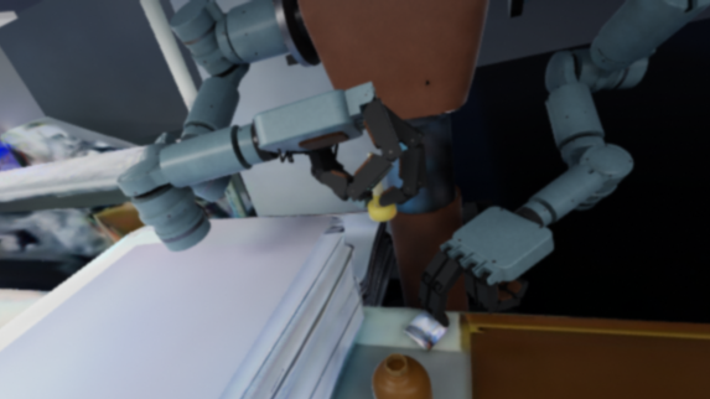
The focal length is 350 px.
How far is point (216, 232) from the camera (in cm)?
62.3
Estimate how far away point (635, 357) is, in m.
0.444
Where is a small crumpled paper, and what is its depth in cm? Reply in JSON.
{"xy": [426, 333], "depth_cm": 54.0}
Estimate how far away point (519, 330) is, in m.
0.519
